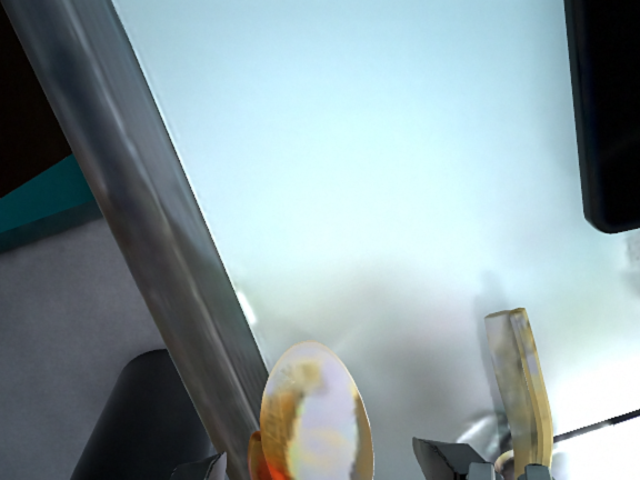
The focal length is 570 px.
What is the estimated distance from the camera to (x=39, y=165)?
0.56 meters

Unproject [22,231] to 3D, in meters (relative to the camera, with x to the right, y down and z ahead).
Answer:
(-0.404, -0.011, 0.767)

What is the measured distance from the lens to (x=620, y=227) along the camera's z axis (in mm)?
214

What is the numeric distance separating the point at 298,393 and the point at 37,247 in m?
0.55

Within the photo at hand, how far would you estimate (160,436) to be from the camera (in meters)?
0.55

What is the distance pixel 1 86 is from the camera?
0.52m

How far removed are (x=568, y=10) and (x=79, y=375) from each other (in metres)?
0.69

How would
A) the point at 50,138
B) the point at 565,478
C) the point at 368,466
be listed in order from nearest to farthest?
the point at 368,466
the point at 565,478
the point at 50,138

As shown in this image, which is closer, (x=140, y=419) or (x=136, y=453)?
(x=136, y=453)

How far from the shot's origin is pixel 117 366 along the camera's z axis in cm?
70.8

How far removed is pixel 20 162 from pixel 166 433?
292 mm

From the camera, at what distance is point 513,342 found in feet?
0.79

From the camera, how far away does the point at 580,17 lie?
7.59 inches

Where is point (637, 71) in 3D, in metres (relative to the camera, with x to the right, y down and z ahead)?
(0.109, -0.058, 0.199)

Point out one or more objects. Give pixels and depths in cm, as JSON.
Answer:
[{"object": "long tan strip", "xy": [530, 406], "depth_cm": 24.9}]

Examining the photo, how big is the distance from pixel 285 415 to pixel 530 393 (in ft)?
0.34

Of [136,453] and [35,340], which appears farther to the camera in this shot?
[35,340]

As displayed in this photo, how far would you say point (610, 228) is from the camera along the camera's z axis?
0.702ft
